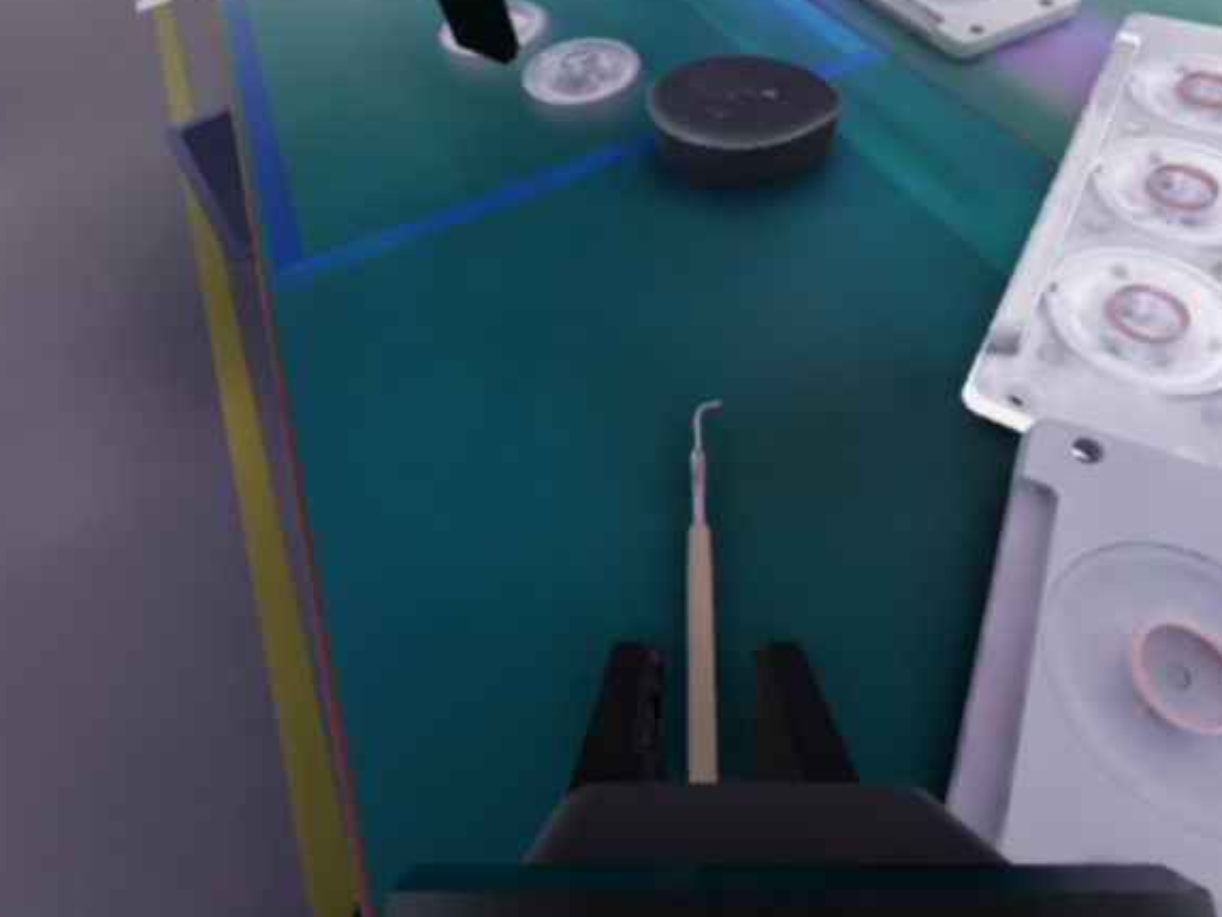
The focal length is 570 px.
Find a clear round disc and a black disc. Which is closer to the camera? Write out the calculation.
Clear round disc: pixel (544, 75), depth ≈ 27.2 cm
Black disc: pixel (768, 111), depth ≈ 21.0 cm
Compare the depths: 21.0 < 27.2
Closer to the camera: black disc
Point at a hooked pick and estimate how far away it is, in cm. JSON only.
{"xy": [704, 700], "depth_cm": 12.6}
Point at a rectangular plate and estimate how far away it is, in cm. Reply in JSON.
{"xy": [1156, 180], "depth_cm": 19.9}
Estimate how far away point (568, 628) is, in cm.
14.1
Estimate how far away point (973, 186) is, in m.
0.211
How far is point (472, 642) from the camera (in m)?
0.141
